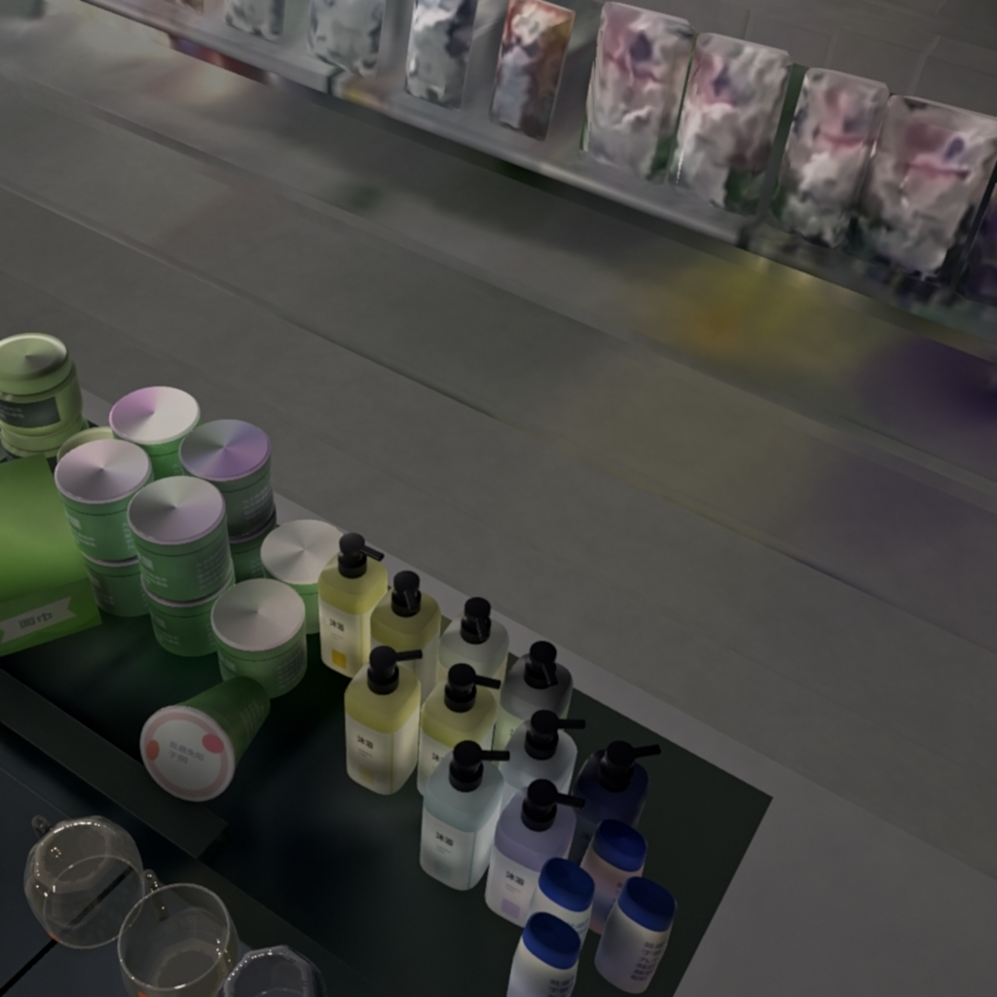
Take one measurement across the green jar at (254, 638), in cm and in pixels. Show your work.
Actual span ≈ 9.2 cm
Opposite edges: (215, 640), (305, 637)
Span in the image = √((305 - 215)² + (640 - 637)²) = 90 px
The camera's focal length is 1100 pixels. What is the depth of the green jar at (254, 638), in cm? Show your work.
Distance from the camera = focal length · actual span / span in the image = 1100 · 9.2 / 90 = 112.4 cm
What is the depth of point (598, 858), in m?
0.937
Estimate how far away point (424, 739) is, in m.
1.031
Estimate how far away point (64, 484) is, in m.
1.109
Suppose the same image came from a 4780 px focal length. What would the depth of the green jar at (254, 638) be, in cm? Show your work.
Distance from the camera = focal length · actual span / span in the image = 4780 · 9.2 / 90 = 488.6 cm
